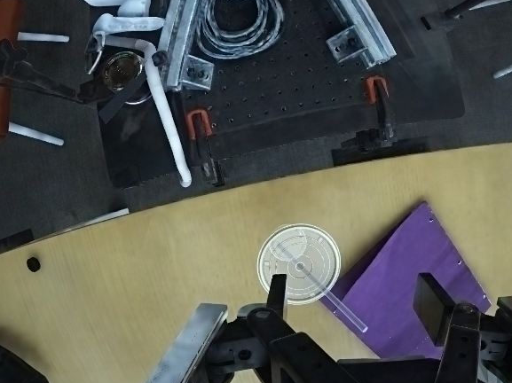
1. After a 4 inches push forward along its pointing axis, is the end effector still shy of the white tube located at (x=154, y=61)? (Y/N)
Y
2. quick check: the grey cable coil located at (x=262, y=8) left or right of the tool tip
left
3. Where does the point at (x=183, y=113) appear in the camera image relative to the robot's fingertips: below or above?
above
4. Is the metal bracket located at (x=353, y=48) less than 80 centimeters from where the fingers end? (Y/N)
Y
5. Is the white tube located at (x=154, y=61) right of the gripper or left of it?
left
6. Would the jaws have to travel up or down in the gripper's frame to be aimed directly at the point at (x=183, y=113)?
up
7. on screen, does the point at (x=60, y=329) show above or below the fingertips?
below
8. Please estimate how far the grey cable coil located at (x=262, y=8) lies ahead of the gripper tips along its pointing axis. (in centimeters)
roughly 30.2 centimeters
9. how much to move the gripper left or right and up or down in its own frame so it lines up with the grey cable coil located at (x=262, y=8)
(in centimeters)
8.7 centimeters left and 27.7 centimeters up
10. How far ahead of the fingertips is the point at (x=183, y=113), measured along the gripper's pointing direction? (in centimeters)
roughly 29.6 centimeters
